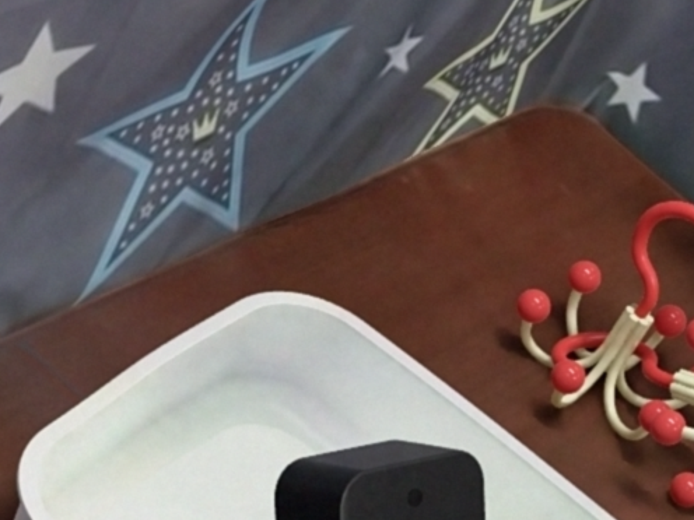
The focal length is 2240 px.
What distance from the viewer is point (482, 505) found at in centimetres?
57.3

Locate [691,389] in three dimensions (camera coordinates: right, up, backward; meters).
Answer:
(0.196, -0.073, -1.267)

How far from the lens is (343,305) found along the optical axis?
4.198ft

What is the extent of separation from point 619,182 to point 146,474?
49.3 cm

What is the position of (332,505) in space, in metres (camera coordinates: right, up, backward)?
(-0.004, -0.060, -0.545)

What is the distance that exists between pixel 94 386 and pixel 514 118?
449 mm

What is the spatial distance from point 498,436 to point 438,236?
0.816ft

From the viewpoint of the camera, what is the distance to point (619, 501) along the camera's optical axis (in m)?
1.25

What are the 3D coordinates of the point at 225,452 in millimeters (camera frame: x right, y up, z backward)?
(-62, -99, -1150)

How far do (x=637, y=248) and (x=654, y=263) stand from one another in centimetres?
17.5

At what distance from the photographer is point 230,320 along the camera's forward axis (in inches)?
44.44

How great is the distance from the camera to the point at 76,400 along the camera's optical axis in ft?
3.74

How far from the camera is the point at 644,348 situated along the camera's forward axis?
131.2 cm

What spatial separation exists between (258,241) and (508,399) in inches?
6.69

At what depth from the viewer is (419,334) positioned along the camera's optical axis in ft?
4.22

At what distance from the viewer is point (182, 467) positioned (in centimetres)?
113.0

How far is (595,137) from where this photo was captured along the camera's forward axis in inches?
59.77

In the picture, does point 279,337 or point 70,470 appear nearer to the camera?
point 70,470

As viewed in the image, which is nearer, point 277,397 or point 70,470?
point 70,470

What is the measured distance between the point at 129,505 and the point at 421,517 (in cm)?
55.3

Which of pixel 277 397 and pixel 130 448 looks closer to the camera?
pixel 130 448
